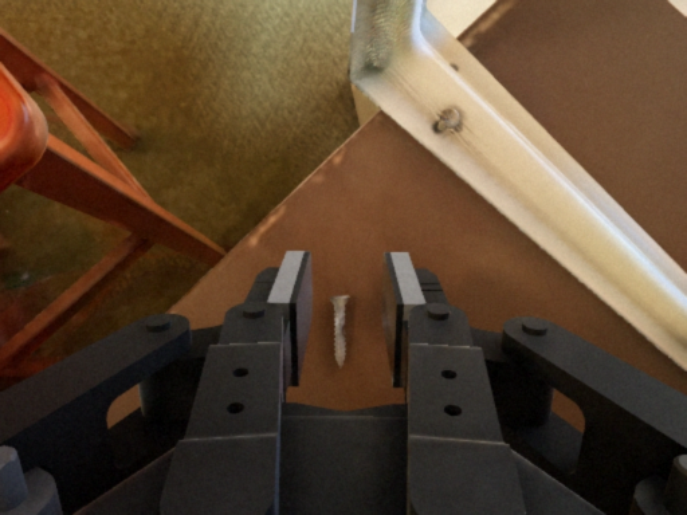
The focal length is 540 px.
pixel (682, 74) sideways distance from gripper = Right by 12 centimetres
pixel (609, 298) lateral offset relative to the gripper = Right by 9 centimetres
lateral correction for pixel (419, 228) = Right
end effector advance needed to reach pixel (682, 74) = 8 centimetres
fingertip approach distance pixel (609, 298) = 3 centimetres
